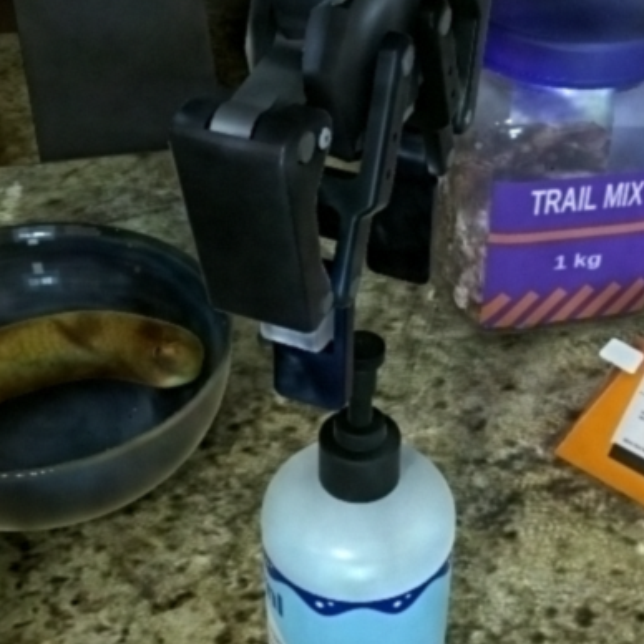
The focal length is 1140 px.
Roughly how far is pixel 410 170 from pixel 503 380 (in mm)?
286

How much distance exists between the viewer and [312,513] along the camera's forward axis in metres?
0.37

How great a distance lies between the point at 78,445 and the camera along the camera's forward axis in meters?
0.56

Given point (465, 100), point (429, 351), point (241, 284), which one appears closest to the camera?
point (241, 284)

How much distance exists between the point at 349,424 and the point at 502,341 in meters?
0.29

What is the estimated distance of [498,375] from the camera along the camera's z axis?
613 millimetres

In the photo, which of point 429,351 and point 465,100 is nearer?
point 465,100

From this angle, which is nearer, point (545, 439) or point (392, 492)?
point (392, 492)

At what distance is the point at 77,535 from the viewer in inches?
20.81

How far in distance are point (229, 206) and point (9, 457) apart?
34.3cm

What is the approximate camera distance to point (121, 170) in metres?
0.78

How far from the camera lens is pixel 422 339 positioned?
0.64 metres

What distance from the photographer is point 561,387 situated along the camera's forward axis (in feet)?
1.98

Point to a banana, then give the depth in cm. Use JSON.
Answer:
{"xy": [55, 344], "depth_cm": 57.3}

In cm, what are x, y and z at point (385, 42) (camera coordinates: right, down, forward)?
(1.5, -6.5, 26.9)

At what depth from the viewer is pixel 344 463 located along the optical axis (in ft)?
1.19

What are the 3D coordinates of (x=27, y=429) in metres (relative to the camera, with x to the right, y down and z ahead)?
(-0.142, 0.052, 0.568)

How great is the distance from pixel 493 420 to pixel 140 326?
0.18 meters
